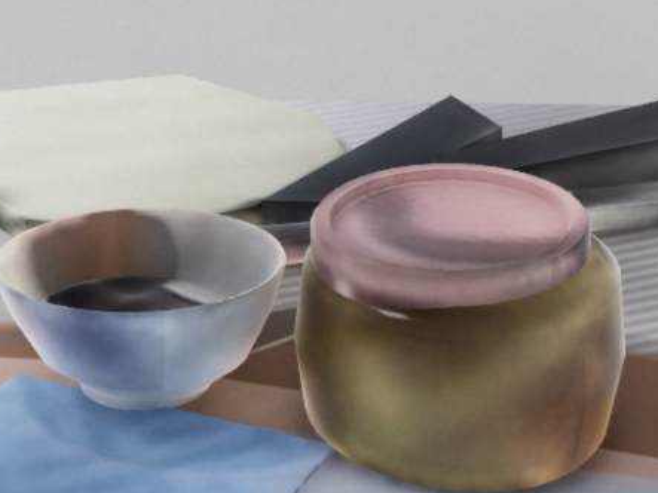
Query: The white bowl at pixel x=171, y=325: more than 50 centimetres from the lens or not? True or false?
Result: True.
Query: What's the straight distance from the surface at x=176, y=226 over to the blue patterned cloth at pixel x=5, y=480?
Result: 13.7 centimetres.
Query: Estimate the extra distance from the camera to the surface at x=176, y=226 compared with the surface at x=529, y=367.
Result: 11.9 centimetres.
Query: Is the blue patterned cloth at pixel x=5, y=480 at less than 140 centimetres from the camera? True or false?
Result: True.
